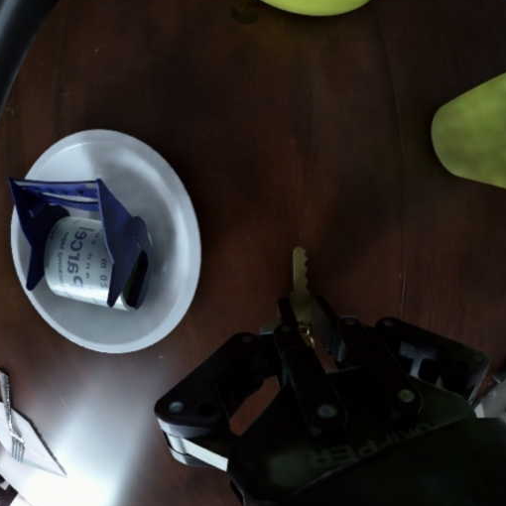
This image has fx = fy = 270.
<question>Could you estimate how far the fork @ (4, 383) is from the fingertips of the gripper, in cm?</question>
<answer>34.2 centimetres.</answer>
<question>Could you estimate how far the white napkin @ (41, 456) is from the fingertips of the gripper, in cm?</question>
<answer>44.3 centimetres.</answer>
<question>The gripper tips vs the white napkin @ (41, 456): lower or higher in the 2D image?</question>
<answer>Higher.</answer>
